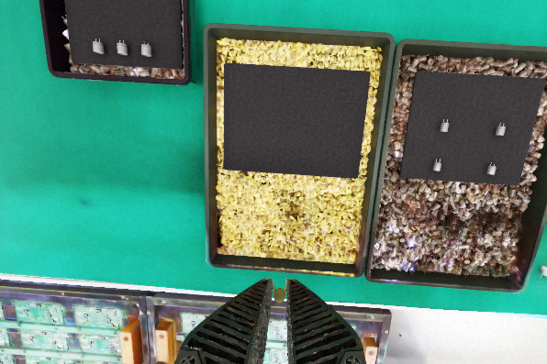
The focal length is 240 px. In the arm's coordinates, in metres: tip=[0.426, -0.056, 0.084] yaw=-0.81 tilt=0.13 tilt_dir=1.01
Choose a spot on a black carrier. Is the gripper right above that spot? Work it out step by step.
Black carrier: at (139, 317)
Going straight down, the gripper lands at: (290, 206)
Gap right in the picture ≈ -0.213 m
Gap up in the picture ≈ -0.169 m
Picture right, in the arm's axes = (cos(yaw), sin(yaw)) = (cos(-0.81), sin(-0.81)) = (0.689, -0.724)
Picture up, in the arm's axes = (-sin(yaw), cos(yaw)) = (0.724, 0.689)
Move = gap right · picture right + gap up · picture up = -0.213 · (0.689, -0.724) + (-0.169) · (0.724, 0.689) = (-0.269, 0.038) m
New position = tip + move = (0.426, -0.056) + (-0.269, 0.038) = (0.157, -0.018) m
Length of the move = √((-0.269)² + 0.038²) = 0.272 m
Lined up (within 0.02 m)? 0.272 ≥ 0.02, so no
